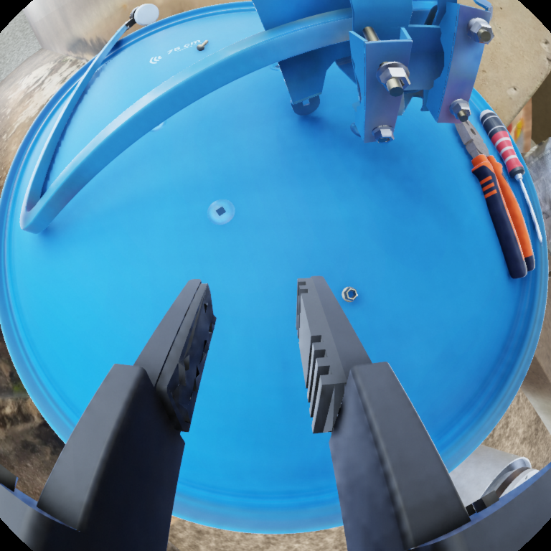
Which sits closer to the camera, the metal mounting bracket located at column 420, row 59 or point column 453, row 322, in this frame? Answer: the metal mounting bracket located at column 420, row 59
does point column 109, row 182 sit closer to the lens than point column 201, row 92 does
Write 1 for yes and 0 for no. Answer: 0
Which is at a greater distance from the camera, point column 404, row 272 or point column 350, row 95? Answer: point column 350, row 95
At what distance from the camera does point column 506, row 143 appear? Answer: ~18.8 cm
Estimate the camera's range to point column 141, row 269. Answer: ~15.9 cm
